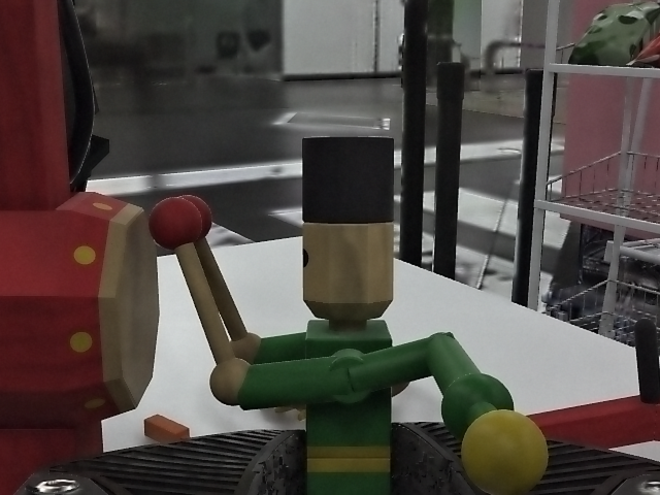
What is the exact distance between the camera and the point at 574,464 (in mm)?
114

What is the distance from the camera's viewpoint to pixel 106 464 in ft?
0.38

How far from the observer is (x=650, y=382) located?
43.6cm

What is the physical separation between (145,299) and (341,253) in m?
0.03

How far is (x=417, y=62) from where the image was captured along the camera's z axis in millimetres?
2089

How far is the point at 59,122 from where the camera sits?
0.14 m

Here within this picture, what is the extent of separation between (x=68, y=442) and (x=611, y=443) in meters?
0.35

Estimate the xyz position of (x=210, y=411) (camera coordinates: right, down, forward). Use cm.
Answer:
(-6.8, 9.3, 52.9)

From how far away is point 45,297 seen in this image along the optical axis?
5.06 inches

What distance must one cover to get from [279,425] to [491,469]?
0.44m

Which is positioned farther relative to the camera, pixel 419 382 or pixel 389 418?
pixel 419 382

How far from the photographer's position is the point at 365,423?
0.14 m

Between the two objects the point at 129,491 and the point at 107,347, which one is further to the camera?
the point at 107,347

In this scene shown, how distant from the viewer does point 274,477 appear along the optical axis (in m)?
0.12

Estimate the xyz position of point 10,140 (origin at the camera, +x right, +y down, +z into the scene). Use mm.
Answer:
(-46, -15, 134)

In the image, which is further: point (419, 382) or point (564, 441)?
point (419, 382)

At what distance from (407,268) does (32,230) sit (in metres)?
0.70
